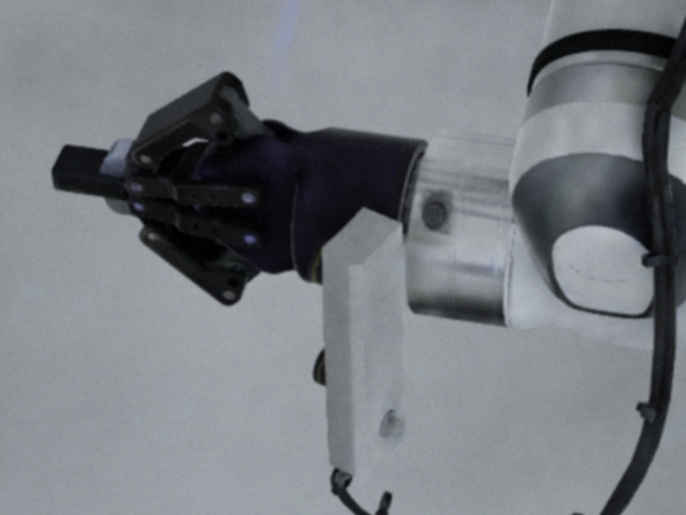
distance from camera to point <526, 345>: 1.86 m
distance from camera to point <426, 450>: 1.93 m
distance from camera to point <325, 69>: 1.70 m
distance from camera to point <261, 197>: 1.31 m
distance from camera to point <549, 378>: 1.88 m
distance from camera to point <14, 150>: 1.75 m
lens-to-point <631, 194> distance: 1.17 m
estimated 3D distance, point <426, 450> to point <325, 69>: 0.34 m
